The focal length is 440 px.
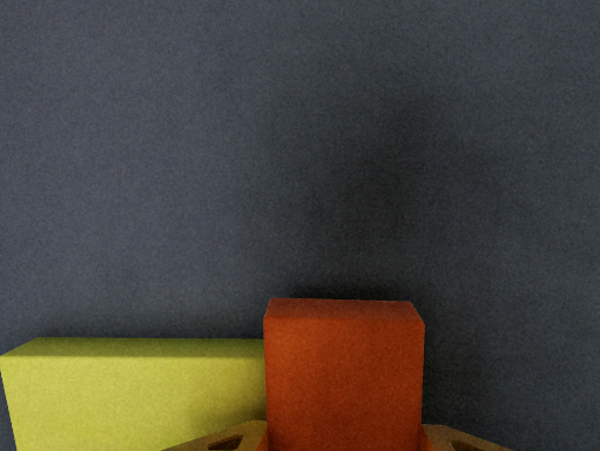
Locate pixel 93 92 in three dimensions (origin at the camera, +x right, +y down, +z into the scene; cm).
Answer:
(-4.6, -2.9, 10.1)

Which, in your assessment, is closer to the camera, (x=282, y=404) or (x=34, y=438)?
(x=282, y=404)

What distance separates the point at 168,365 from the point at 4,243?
2.03 inches

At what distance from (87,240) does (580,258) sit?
115 mm

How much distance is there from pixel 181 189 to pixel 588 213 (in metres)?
0.092

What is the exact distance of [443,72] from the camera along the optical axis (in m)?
0.093

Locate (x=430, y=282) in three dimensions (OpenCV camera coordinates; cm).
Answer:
(3.1, 1.3, 10.0)

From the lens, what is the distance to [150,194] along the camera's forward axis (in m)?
0.104

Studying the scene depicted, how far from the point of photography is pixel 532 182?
0.094 meters

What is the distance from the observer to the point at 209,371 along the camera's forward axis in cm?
9.6

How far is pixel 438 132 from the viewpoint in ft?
0.310

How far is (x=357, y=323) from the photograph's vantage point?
7.8 cm

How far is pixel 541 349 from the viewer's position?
99 mm

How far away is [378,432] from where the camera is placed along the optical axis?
0.263 ft

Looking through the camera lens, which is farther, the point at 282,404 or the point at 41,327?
the point at 41,327

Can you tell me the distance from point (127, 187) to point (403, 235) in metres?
0.065

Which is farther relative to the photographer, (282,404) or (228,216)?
(228,216)

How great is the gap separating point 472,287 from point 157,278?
75 mm

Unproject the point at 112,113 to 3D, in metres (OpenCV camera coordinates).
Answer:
(-0.042, -0.025, 0.102)

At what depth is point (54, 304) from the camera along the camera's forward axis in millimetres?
111

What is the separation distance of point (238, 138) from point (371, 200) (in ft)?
0.108
